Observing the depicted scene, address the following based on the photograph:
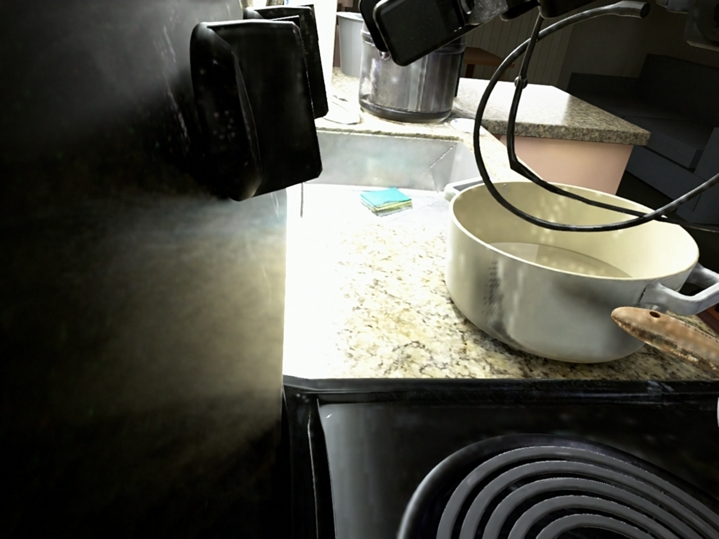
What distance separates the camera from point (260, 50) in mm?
123

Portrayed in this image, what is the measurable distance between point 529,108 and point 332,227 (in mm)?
1142

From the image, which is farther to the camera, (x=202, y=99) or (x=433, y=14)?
(x=433, y=14)

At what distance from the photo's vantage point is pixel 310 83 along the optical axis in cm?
19.9

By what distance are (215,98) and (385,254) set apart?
0.559 metres

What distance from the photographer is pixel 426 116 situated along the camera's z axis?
1.265 metres

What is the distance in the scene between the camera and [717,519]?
0.291 meters

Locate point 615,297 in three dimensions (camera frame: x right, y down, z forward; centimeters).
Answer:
(22.3, 2.5, 44.6)

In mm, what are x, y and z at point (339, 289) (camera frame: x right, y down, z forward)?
(-23, 23, 583)

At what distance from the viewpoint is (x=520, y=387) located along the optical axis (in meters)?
0.375

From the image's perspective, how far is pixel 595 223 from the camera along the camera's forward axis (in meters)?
0.637

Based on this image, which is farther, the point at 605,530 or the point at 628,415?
the point at 628,415

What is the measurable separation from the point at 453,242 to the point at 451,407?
8.62 inches

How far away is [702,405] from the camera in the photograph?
0.389 metres

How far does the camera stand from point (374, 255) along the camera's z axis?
2.169 ft

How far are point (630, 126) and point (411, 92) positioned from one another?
0.745 metres

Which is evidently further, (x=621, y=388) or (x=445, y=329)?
(x=445, y=329)
